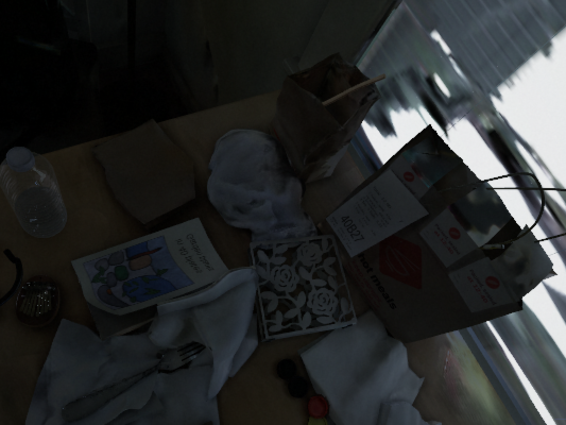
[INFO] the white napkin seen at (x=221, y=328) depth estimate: 653mm.
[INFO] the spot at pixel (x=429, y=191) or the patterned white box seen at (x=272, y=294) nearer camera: The spot at pixel (x=429, y=191).
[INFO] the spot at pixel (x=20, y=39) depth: 888mm.
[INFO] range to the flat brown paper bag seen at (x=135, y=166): 748mm.
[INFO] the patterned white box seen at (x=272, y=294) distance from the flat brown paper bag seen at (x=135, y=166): 307mm.
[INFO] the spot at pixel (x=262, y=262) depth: 769mm.
